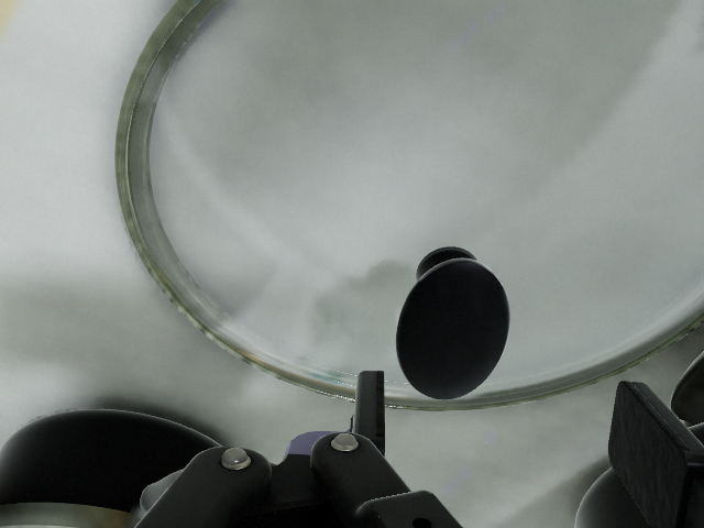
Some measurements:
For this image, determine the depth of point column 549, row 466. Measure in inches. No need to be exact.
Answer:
approximately 15 inches
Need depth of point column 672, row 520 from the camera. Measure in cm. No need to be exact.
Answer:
approximately 13 centimeters
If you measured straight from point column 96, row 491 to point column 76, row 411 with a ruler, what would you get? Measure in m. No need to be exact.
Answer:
approximately 0.05 meters
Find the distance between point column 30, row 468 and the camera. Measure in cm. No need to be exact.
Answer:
approximately 32 centimeters
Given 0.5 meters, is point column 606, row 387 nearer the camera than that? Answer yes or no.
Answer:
yes
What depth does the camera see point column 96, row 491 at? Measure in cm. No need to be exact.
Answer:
approximately 31 centimeters
